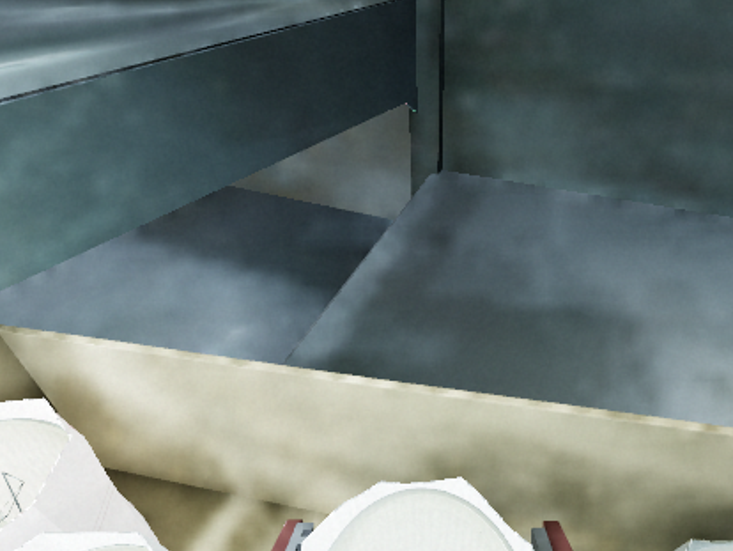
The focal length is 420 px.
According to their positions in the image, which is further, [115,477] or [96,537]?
[115,477]

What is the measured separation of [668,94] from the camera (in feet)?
0.923

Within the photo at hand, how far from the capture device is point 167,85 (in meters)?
0.162

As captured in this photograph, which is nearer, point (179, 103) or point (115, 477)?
point (179, 103)

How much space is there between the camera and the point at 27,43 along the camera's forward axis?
19.0 centimetres

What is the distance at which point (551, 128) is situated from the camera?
0.343 metres

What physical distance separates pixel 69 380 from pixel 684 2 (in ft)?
1.354

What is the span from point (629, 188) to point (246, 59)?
0.338 m

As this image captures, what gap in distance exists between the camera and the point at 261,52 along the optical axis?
0.194 meters

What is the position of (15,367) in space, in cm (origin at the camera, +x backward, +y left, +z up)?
(-18.2, 12.2, -2.8)

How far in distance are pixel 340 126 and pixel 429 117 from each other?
0.479 feet

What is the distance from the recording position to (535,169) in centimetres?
37.5

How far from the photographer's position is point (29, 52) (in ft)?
0.574

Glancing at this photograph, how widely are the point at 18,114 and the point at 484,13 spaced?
1.053 ft

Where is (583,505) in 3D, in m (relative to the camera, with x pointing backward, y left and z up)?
(-0.142, -0.074, -0.072)

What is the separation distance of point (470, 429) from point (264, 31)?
0.645 ft

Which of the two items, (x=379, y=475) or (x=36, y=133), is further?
(x=379, y=475)

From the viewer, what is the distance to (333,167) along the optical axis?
1.622 ft

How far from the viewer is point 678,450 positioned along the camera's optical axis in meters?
0.112

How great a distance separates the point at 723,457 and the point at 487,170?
0.335 metres

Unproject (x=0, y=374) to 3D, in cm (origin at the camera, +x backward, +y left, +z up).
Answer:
(-17.8, 12.3, -2.9)

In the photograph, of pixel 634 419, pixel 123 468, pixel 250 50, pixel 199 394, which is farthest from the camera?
pixel 123 468

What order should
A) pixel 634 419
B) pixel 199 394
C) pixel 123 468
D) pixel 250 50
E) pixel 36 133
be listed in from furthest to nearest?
pixel 123 468
pixel 250 50
pixel 199 394
pixel 36 133
pixel 634 419
